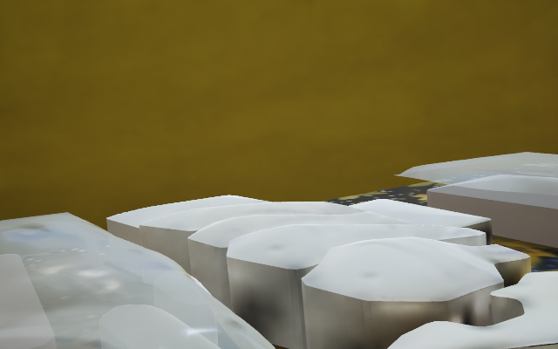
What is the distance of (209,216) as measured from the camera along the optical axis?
221mm

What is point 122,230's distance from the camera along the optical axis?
25.1 centimetres

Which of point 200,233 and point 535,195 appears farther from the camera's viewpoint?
point 535,195

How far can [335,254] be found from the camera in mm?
163

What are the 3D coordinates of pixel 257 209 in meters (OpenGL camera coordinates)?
(-0.008, -0.013, -0.226)

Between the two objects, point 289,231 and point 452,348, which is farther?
point 289,231

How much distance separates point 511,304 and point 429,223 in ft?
0.345

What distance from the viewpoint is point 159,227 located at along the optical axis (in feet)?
0.732

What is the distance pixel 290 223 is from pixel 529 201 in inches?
4.37

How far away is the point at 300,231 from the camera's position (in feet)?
0.582

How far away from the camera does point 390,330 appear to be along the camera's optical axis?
14.0 centimetres

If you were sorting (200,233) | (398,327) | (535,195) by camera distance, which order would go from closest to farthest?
(398,327) → (200,233) → (535,195)

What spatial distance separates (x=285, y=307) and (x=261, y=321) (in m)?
0.011

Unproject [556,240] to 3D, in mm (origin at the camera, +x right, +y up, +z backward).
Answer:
(105, -25, -240)

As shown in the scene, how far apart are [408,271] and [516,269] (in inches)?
1.65

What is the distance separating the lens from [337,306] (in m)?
0.146

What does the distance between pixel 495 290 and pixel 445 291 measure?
0.59 inches

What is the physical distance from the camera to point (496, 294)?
142 millimetres

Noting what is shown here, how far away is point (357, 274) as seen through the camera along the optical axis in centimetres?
14.9

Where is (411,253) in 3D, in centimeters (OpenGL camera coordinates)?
(3.2, -1.9, -15.5)

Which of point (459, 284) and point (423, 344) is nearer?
point (423, 344)

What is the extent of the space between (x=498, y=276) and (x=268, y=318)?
5.8cm

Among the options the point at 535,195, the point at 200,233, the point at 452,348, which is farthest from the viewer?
the point at 535,195
